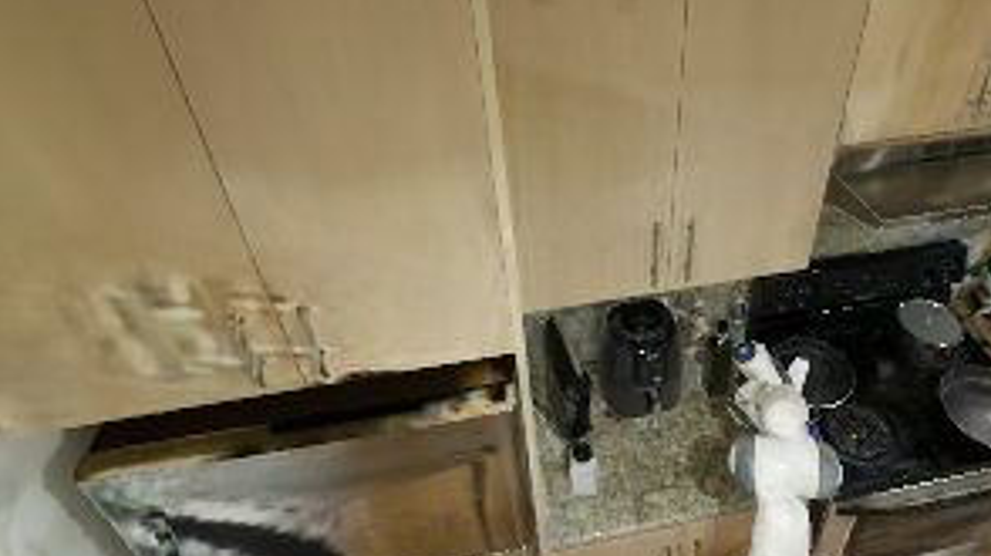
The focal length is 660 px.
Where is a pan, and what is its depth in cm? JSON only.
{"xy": [965, 402], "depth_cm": 207.4}
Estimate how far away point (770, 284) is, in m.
2.16
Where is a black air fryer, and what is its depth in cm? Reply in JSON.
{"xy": [652, 328], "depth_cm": 200.1}
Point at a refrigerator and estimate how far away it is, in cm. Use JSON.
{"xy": [325, 513], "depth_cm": 126.0}
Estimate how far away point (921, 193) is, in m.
1.62
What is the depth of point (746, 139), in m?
1.53
